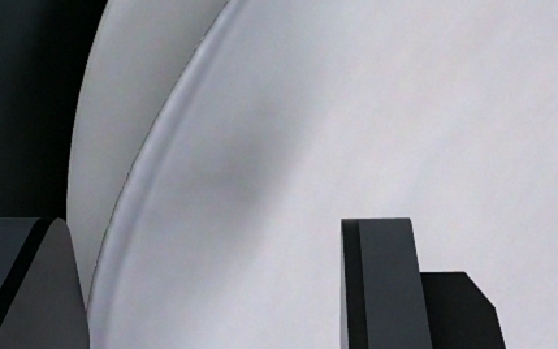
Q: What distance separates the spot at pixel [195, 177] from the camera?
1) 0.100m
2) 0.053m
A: 1
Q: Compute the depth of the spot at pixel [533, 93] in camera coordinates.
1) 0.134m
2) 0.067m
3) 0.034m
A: 1
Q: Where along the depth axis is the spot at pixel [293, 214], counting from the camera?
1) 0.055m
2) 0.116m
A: 2
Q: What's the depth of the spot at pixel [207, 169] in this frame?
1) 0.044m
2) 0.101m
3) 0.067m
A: 2
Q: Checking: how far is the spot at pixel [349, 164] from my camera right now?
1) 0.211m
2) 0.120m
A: 2
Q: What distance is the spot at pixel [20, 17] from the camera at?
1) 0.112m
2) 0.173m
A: 1
